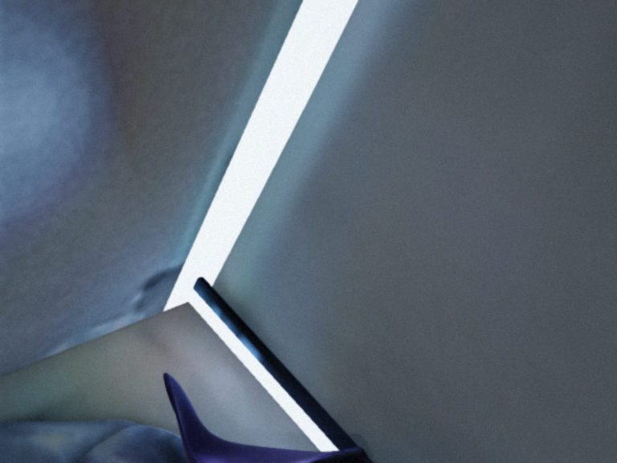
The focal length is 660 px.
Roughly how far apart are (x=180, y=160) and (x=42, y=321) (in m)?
0.163

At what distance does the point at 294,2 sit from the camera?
45.2cm

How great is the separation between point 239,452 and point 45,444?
0.131 metres

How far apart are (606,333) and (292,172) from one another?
26.6cm

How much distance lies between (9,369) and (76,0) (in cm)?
31.2

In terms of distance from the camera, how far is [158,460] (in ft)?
1.484

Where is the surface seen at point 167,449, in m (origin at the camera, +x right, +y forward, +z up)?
(-0.100, 0.469, -0.155)

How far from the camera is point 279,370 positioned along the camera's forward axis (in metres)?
0.582

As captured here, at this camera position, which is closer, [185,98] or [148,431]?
[185,98]

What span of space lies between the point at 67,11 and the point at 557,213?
0.307 metres

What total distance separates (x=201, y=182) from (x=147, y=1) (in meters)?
0.186

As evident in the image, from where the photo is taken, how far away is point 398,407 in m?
0.526

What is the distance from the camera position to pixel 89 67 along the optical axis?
0.364 metres

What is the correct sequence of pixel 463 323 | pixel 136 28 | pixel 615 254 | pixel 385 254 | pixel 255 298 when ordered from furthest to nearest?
pixel 255 298
pixel 385 254
pixel 463 323
pixel 615 254
pixel 136 28

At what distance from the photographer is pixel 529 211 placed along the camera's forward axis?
42.7 centimetres

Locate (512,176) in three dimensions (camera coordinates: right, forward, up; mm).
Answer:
(133, 430, 36)

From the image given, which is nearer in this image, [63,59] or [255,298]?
[63,59]

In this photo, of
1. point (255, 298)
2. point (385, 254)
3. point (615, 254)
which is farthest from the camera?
point (255, 298)

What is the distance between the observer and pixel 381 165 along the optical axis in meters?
0.492

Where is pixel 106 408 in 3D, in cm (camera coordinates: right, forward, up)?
(-16.2, 52.8, -14.2)

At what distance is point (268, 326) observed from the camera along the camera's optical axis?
0.600 m

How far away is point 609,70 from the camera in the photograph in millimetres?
380

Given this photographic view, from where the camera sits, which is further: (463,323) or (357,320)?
(357,320)
